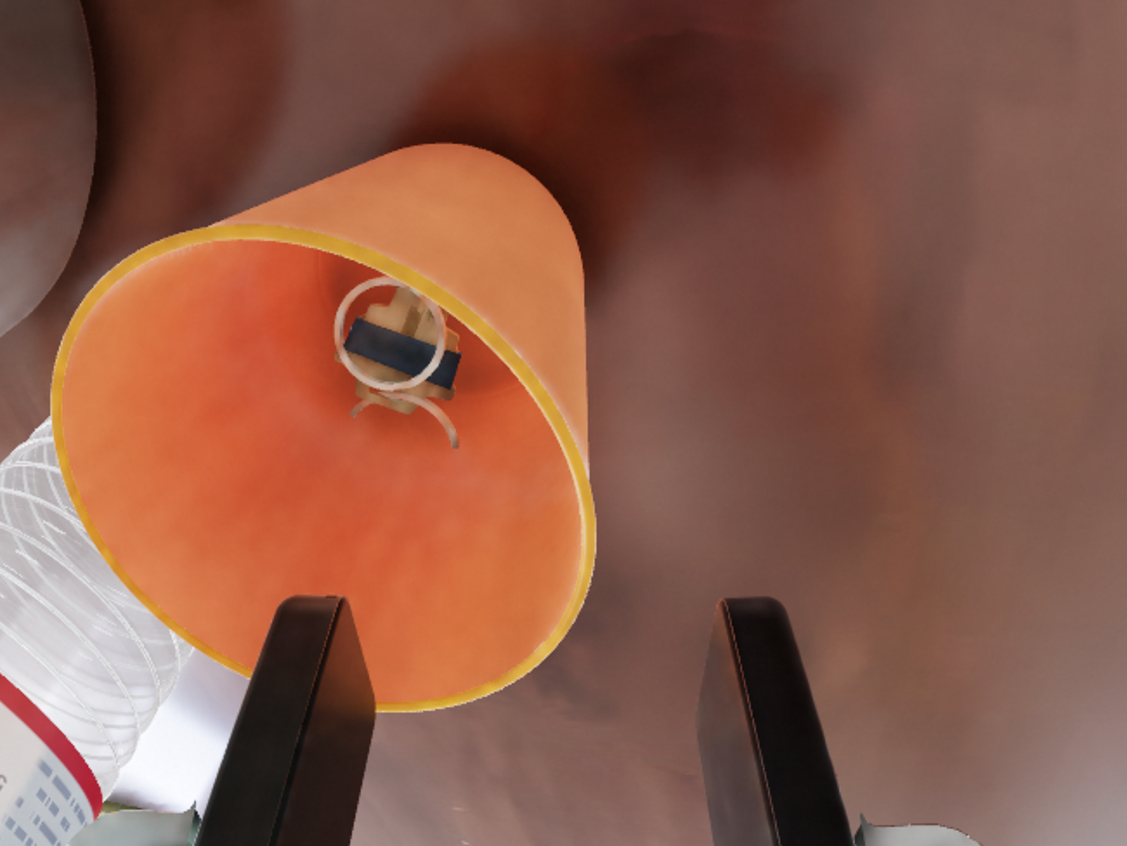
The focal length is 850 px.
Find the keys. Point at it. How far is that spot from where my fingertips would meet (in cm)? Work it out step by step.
Where the fingertips would meet: pixel (529, 647), depth ≈ 8.6 cm
Keys: pixel (371, 351), depth ≈ 16.4 cm
Forward = object depth − fingertip depth = 16.4 − 8.6 = 7.8 cm
Right of the fingertips ≈ -3.4 cm
Down from the fingertips ≈ -3.1 cm
Straight-line distance = √(forward² + right² + down²) = √(7.8² + (-3.4)² + (-3.1)²) = 9.1 cm
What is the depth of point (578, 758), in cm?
25.1
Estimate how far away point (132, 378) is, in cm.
11.9
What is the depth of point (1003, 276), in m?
0.161
